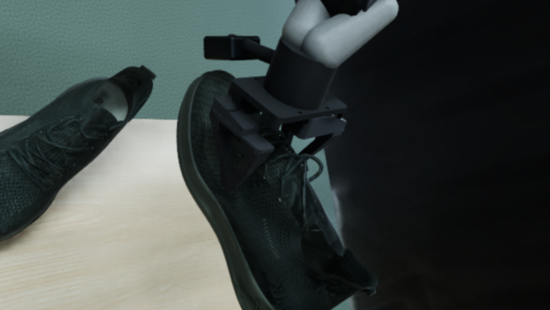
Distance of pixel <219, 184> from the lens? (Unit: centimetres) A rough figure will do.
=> 49 centimetres
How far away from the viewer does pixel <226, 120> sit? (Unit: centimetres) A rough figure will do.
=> 44 centimetres
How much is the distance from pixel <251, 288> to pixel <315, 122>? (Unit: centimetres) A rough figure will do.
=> 17 centimetres
